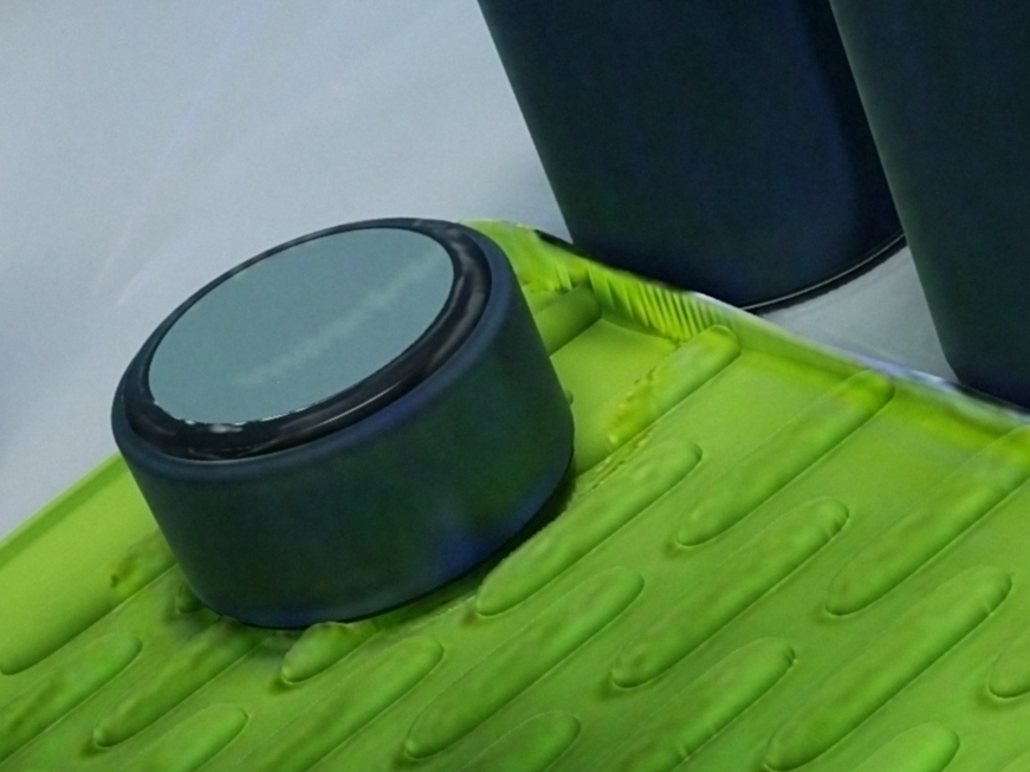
[request] Any idea how wide the lid is, in centimeters? Reply in plain English.
[reply] Measured across, the lid comes to 6.2 cm.
[request] What's the z-distance of the lid from the camera, in centimeters? Reply in plain English.
[reply] The lid lies at roughly 41.2 cm from the camera.
